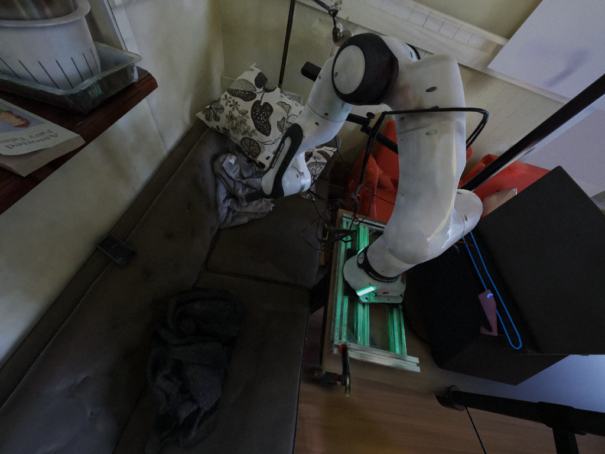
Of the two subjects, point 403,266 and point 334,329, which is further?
point 334,329

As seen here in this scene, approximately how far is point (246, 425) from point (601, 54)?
2.20 m

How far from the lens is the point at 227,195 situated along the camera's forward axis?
1.15 m

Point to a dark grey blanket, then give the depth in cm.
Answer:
(205, 339), 68.7 cm

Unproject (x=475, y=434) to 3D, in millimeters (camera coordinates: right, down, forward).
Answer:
(1062, 1273, 1273)

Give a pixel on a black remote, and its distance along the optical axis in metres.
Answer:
(115, 252), 0.652 metres

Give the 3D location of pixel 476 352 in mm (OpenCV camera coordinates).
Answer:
(505, 363, 601)

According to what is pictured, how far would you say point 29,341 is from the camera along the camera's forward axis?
55.5 centimetres

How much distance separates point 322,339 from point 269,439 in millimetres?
420

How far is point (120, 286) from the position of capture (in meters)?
0.65

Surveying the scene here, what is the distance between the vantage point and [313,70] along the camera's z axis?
71.1 centimetres

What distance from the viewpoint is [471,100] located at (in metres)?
1.23

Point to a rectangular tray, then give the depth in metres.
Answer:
(80, 101), 0.480 metres

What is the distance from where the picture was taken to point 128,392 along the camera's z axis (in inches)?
27.02

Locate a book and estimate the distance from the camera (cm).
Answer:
[32, 134], 41.6 cm

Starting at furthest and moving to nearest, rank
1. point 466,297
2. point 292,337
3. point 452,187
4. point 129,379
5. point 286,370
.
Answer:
point 292,337
point 286,370
point 129,379
point 466,297
point 452,187

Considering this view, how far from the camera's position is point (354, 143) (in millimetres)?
1578

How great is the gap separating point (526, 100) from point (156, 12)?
1.85 m

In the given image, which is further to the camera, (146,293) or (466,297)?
(146,293)

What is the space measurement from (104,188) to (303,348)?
0.96 m

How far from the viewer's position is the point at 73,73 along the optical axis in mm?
483
